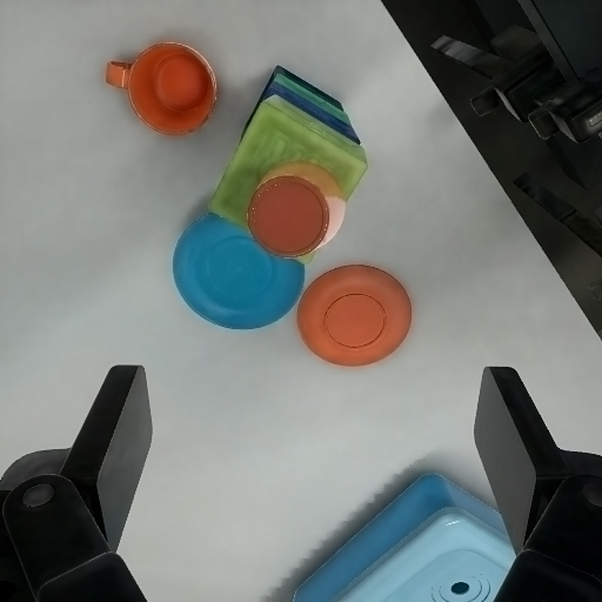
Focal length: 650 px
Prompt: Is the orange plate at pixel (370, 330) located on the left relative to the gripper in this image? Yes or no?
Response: no

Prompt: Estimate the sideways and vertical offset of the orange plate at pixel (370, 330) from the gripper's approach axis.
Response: right by 57 mm / down by 190 mm

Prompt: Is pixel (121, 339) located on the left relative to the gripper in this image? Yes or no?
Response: yes

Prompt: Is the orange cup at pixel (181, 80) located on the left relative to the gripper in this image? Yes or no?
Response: yes

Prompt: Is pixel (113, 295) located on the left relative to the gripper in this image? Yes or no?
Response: yes

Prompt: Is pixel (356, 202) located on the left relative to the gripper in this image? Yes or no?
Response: no

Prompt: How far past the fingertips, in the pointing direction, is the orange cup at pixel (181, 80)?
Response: 352 mm

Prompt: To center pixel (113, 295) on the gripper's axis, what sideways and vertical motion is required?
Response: left by 159 mm / down by 160 mm

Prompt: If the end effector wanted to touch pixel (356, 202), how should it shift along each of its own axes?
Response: right by 41 mm / down by 80 mm / forward by 354 mm

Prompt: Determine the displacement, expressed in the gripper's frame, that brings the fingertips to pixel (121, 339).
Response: left by 157 mm / down by 201 mm / forward by 347 mm

